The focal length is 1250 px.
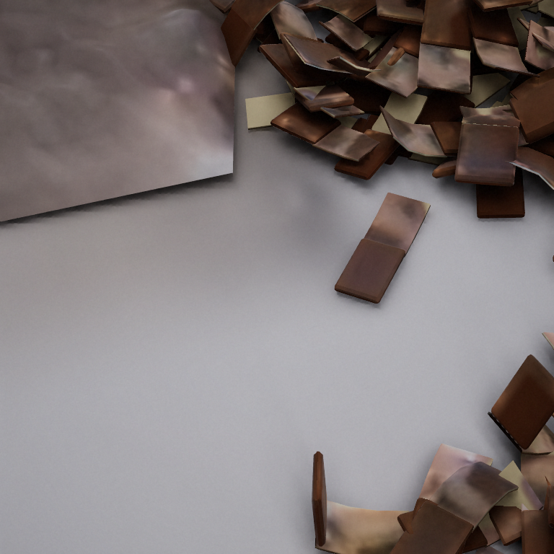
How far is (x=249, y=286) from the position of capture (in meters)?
0.407

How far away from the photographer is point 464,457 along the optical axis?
0.355 metres

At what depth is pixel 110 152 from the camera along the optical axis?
1.433 ft

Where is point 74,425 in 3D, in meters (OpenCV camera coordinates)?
(-0.062, 0.045, 0.381)

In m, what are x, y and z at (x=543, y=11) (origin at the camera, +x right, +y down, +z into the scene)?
(0.097, -0.097, 0.455)

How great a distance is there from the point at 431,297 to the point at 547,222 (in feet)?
0.160

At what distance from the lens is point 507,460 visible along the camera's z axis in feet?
1.169

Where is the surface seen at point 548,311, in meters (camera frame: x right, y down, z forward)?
(0.084, 0.011, 0.387)

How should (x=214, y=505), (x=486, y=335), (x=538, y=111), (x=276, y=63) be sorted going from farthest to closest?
1. (x=276, y=63)
2. (x=538, y=111)
3. (x=486, y=335)
4. (x=214, y=505)

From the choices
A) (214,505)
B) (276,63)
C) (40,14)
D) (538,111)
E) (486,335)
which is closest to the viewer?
(214,505)

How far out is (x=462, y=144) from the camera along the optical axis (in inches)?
16.09

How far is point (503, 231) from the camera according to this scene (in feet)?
1.341

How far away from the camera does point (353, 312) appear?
1.297ft

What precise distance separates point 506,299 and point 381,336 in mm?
41

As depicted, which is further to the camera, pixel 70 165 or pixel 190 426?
pixel 70 165

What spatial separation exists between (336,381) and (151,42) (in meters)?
0.155

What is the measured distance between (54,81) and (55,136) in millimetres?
24

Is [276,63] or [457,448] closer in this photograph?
[457,448]

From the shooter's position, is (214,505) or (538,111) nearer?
(214,505)

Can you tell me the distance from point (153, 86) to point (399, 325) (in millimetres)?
128

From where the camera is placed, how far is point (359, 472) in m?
0.360

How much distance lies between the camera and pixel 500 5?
0.424 meters

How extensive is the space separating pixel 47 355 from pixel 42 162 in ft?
0.250
